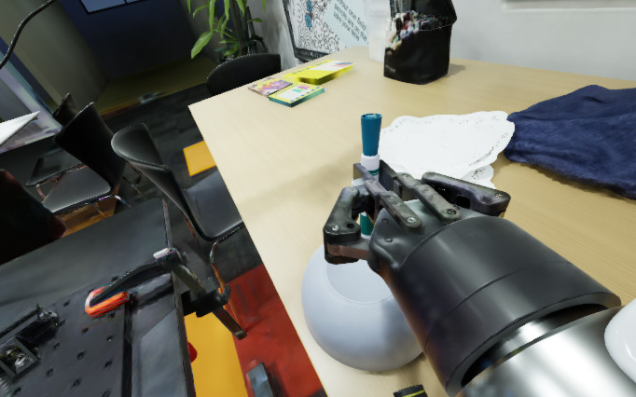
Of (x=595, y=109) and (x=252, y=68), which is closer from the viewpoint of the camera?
(x=595, y=109)

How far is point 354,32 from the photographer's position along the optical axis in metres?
1.370

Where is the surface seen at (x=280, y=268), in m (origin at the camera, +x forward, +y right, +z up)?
(0.396, -0.060, -0.108)

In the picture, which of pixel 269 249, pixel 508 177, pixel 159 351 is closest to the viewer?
pixel 159 351

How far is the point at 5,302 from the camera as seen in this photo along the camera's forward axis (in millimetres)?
308

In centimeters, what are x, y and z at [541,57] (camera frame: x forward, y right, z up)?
(76.6, 64.7, 41.3)

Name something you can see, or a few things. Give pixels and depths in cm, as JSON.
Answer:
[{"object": "doily", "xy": [457, 140], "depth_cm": 55.3}, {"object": "marker", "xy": [371, 162], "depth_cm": 23.1}, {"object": "chair", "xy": [93, 147], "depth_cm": 114.7}]

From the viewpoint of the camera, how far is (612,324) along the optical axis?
7.2 cm

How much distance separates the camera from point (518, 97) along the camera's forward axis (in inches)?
25.61

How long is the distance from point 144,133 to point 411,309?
109.8 centimetres

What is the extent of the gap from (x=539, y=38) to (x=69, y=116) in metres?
2.215

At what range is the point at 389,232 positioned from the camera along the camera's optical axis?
0.159 meters

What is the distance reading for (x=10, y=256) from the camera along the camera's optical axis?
81.4 cm

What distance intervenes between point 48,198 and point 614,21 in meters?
2.293

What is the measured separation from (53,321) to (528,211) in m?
0.616

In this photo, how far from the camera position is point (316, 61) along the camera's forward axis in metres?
1.260

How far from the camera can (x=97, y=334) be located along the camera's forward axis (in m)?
0.243

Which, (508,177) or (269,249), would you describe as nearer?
(269,249)
